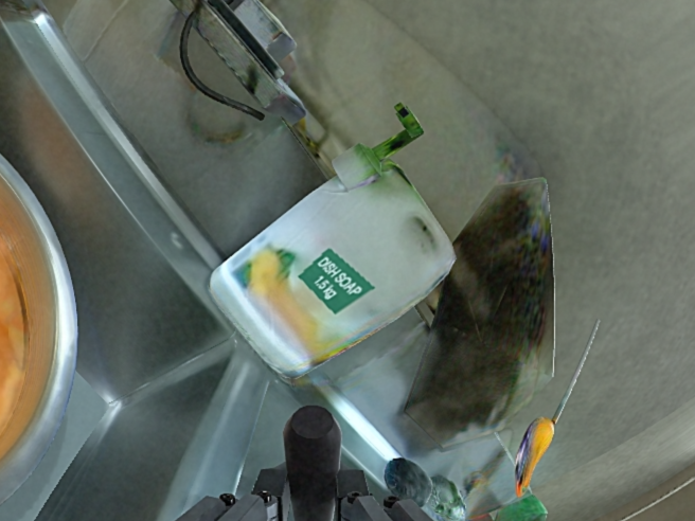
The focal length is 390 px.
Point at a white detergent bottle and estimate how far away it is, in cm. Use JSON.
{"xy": [387, 245], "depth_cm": 35.6}
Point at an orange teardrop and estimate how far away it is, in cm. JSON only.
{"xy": [533, 450], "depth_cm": 35.2}
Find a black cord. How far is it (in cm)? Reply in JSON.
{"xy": [183, 53], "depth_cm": 31.1}
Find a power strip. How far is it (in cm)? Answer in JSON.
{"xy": [257, 76], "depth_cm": 33.4}
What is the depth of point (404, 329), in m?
0.473
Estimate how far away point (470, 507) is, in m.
0.628
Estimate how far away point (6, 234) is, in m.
0.329
